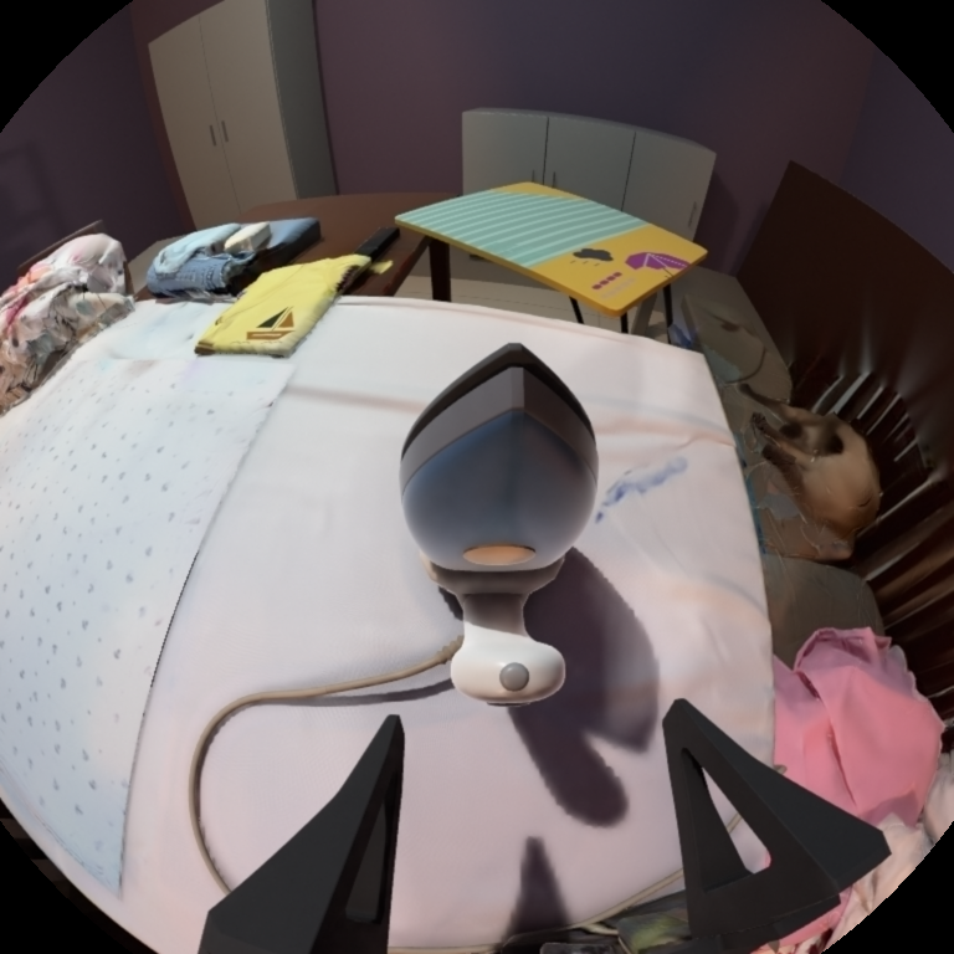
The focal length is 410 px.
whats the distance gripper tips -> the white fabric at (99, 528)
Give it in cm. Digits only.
39.6
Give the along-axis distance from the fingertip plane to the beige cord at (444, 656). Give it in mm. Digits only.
80
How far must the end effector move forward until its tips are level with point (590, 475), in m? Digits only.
0.060
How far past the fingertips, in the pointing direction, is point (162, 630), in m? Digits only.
0.086
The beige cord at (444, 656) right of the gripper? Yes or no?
no
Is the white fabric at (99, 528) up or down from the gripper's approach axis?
down
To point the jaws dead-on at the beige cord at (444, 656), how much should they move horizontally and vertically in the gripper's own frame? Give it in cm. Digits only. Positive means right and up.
(-3.6, -6.4)
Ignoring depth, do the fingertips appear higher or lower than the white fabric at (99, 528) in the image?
lower
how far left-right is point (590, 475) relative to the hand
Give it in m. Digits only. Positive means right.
0.020
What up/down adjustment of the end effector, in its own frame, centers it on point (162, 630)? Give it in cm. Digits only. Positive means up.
-8.3
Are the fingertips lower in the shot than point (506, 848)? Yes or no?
no
